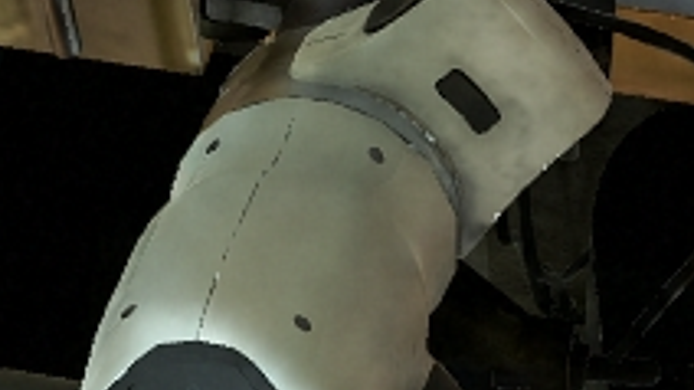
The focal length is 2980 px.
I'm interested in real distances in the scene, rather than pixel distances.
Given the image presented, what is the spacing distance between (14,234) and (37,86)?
9.5cm

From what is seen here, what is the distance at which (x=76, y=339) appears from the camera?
4.924 ft

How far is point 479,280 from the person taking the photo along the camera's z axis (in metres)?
0.962

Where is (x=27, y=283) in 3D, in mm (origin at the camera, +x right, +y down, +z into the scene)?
(-162, 45, 1522)

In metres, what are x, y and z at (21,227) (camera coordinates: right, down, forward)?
(-0.168, 0.017, 1.542)

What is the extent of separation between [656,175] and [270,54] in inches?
25.07

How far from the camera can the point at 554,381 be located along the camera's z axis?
0.958 m

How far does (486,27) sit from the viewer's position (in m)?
0.868

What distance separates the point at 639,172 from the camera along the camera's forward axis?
1.515 metres

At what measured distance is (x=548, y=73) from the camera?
2.864ft

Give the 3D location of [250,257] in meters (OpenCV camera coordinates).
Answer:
(-0.026, 0.017, 0.802)

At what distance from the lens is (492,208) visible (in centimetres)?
88.9

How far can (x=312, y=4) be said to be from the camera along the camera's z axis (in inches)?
37.15

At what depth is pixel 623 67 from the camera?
1169mm
